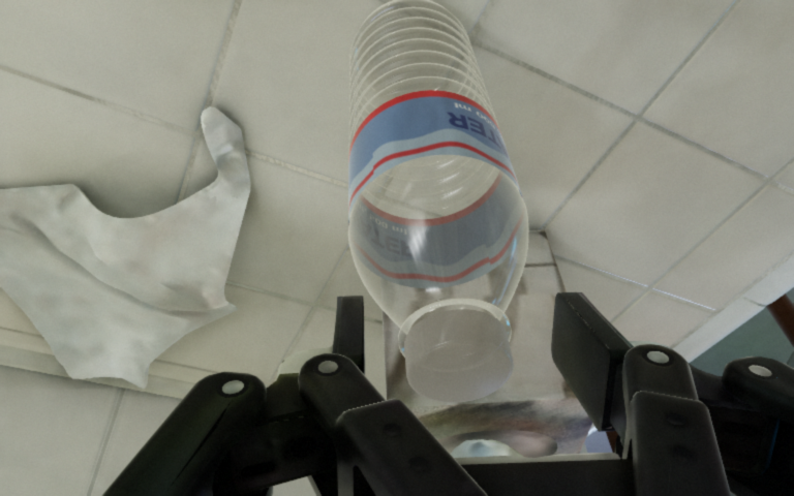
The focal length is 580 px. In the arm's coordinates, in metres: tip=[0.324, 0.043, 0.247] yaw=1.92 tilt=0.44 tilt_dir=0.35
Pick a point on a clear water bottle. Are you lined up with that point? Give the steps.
Clear water bottle: pixel (411, 111)
Where the gripper would land: (412, 59)
Offset right in the picture ~ -0.010 m
Offset up in the picture ~ 0.030 m, after correcting for the viewing angle (in raw pixels, the point is below the landing spot)
Picture right, in the arm's axes = (cos(yaw), sin(yaw)) = (cos(1.92), sin(1.92)) = (-0.342, 0.940)
Picture up, in the arm's axes = (-sin(yaw), cos(yaw)) = (-0.940, -0.342)
Move = offset right * picture right + offset up * picture up = -0.010 * (-0.342, 0.940) + 0.030 * (-0.940, -0.342) = (-0.025, -0.020) m
Goal = tip + move = (0.324, 0.043) + (-0.025, -0.020) = (0.299, 0.023) m
Distance to move = sqrt((-0.025)**2 + (-0.020)**2) = 0.032 m
Lined up (within 0.02 m)? 0.032 >= 0.02, so no
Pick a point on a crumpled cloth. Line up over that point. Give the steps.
Crumpled cloth: pixel (102, 320)
Where the gripper would land: (412, 59)
Offset right in the picture ~ -0.208 m
Offset up in the picture ~ -0.192 m
Picture right, in the arm's axes = (cos(yaw), sin(yaw)) = (cos(1.92), sin(1.92)) = (-0.342, 0.940)
Picture up, in the arm's axes = (-sin(yaw), cos(yaw)) = (-0.940, -0.342)
Move = offset right * picture right + offset up * picture up = -0.208 * (-0.342, 0.940) + (-0.192) * (-0.940, -0.342) = (0.252, -0.130) m
Goal = tip + move = (0.324, 0.043) + (0.252, -0.130) = (0.576, -0.087) m
Distance to move = sqrt(0.252**2 + (-0.130)**2) = 0.284 m
Lined up before the move (within 0.02 m)? 0.284 >= 0.02, so no
